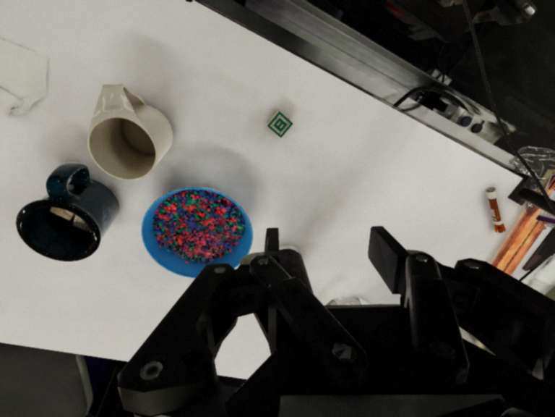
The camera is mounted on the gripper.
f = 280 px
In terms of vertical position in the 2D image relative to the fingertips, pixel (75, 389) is further down.
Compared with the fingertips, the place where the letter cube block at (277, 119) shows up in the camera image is higher.
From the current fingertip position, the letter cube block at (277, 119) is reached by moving 25 millimeters left, 64 millimeters up and 281 millimeters forward.
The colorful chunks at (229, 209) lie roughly 301 millimeters from the fingertips.
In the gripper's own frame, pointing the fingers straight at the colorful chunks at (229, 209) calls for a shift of 103 millimeters left and 77 millimeters down.
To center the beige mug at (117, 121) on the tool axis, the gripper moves 254 millimeters left and 61 millimeters up.
